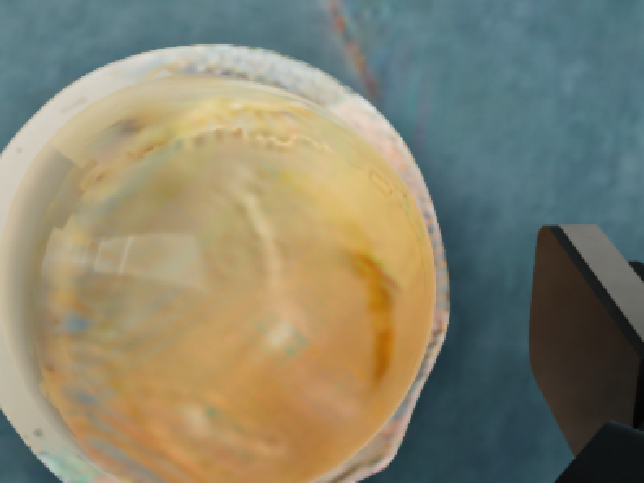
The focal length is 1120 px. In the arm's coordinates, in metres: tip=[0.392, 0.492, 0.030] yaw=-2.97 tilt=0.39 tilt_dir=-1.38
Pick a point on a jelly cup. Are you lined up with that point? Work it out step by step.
Jelly cup: pixel (257, 272)
Where the gripper would land: (217, 270)
Error right in the picture ≈ 0.006 m
Error up in the picture ≈ 0.000 m
Picture right, in the arm's axes = (cos(yaw), sin(yaw)) = (cos(-2.97), sin(-2.97)) = (-0.985, -0.171)
Picture up, in the arm's axes = (-sin(yaw), cos(yaw)) = (0.171, -0.985)
Move = error right · picture right + error up · picture up = 0.006 · (-0.985, -0.171) + 0.000 · (0.171, -0.985) = (-0.006, -0.001) m
Target = tip + move = (0.392, 0.492) + (-0.006, -0.001) = (0.386, 0.491) m
Distance to move = √((-0.006)² + (-0.001)²) = 0.006 m
Lined up (within 0.02 m)? 0.006 < 0.02, so yes
